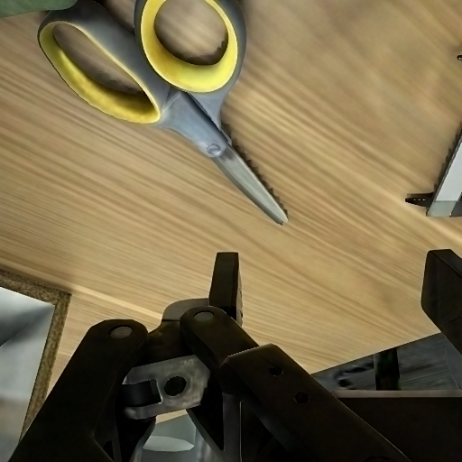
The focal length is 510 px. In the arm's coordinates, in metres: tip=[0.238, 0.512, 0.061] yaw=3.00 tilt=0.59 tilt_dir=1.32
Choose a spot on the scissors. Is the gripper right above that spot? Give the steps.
Scissors: pixel (192, 87)
Where the gripper would land: (313, 44)
Offset right in the picture ≈ -0.057 m
Offset up in the picture ≈ -0.013 m
Picture right, in the arm's axes = (cos(yaw), sin(yaw)) = (cos(3.00), sin(3.00)) = (-0.990, 0.141)
Picture up, in the arm's axes = (-sin(yaw), cos(yaw)) = (-0.141, -0.990)
Move = offset right · picture right + offset up · picture up = -0.057 · (-0.990, 0.141) + (-0.013) · (-0.141, -0.990) = (0.058, 0.005) m
Target = tip + move = (0.238, 0.512) + (0.058, 0.005) = (0.296, 0.517) m
Distance to move = √(0.058² + 0.005²) = 0.058 m
Lined up (within 0.02 m)? 0.058 ≥ 0.02, so no
